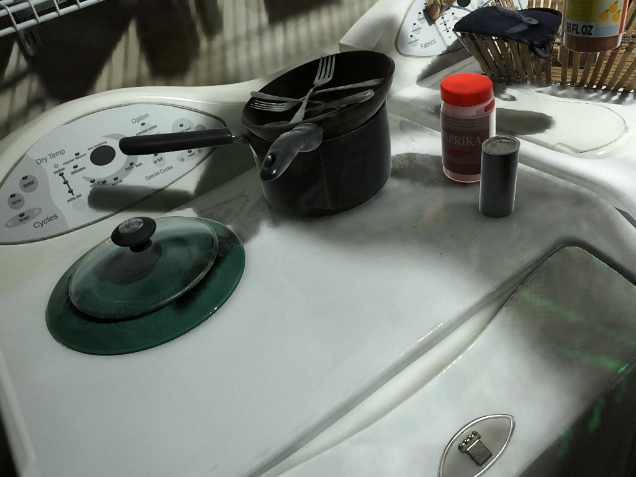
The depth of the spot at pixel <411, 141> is eighty-six centimetres.
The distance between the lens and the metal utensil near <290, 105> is seventy-five centimetres.
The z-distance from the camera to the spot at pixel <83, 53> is one hundred centimetres.
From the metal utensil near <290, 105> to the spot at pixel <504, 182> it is twenty-nine centimetres.
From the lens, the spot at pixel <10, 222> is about seventy-three centimetres away.
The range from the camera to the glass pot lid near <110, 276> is sixty-five centimetres.
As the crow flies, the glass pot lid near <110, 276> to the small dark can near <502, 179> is forty-six centimetres.
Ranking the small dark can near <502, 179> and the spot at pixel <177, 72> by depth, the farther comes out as the spot at pixel <177, 72>.
